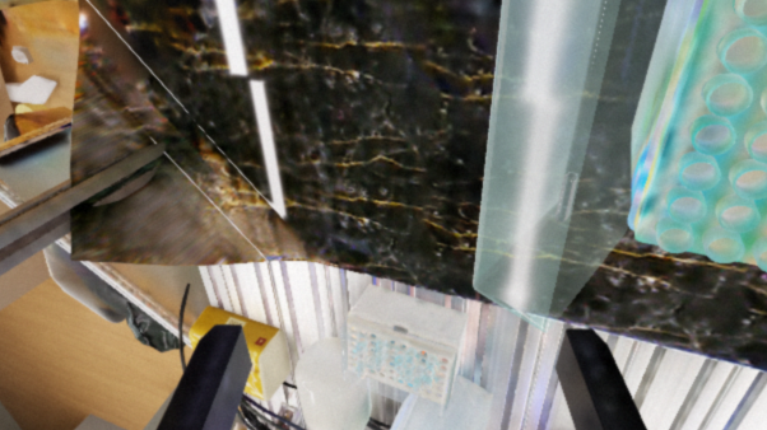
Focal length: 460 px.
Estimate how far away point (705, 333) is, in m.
0.39
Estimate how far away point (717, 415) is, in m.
0.43
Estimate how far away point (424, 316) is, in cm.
47.4
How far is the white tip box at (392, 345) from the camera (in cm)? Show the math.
Real size ≈ 12.1 cm
Endpoints: (340, 330), (458, 366)
Apparent size = √((458 - 340)² + (366 - 330)²) = 123 px
Distance from the camera = focal length × real size / apparent size = 460 × 12.1 / 123 = 45.3 cm
